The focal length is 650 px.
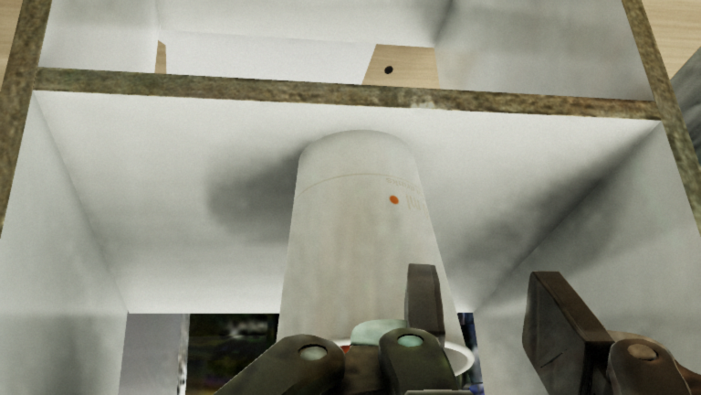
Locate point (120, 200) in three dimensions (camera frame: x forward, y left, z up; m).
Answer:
(0.360, 0.127, -0.002)

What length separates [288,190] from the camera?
1.181 ft

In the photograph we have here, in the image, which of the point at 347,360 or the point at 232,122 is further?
the point at 232,122

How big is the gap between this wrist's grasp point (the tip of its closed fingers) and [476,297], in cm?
38.0

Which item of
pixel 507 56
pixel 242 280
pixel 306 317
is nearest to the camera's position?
pixel 306 317

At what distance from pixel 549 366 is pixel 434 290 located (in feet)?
0.104

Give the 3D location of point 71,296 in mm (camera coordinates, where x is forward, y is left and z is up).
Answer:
(345, 147, -52)

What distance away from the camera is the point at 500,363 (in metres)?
0.508

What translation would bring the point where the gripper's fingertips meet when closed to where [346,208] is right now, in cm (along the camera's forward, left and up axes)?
(11.7, 3.5, 2.2)

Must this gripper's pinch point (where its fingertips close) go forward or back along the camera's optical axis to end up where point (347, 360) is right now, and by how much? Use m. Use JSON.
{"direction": "back", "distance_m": 0.043}

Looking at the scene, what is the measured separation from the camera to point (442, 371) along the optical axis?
0.112 m

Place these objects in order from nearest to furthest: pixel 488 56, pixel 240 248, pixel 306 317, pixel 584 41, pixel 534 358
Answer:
pixel 534 358, pixel 306 317, pixel 584 41, pixel 240 248, pixel 488 56

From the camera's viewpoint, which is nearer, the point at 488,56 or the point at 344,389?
the point at 344,389

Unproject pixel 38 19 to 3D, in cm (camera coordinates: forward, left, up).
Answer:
(29.0, 13.8, 7.9)

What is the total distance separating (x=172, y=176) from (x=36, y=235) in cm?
7.7

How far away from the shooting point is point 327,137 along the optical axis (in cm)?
31.3

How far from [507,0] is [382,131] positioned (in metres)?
0.260

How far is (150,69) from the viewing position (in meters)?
0.601

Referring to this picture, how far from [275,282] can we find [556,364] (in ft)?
1.162

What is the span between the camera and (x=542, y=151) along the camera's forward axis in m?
0.338

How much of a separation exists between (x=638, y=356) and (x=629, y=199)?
0.805 ft

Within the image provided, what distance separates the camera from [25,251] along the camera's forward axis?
10.57 inches

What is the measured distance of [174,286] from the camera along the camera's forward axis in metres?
0.479

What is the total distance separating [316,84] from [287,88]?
1.4cm

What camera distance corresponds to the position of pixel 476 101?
0.306 meters

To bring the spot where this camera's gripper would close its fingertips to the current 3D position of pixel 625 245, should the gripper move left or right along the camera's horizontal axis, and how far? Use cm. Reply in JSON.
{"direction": "right", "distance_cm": 11.3}
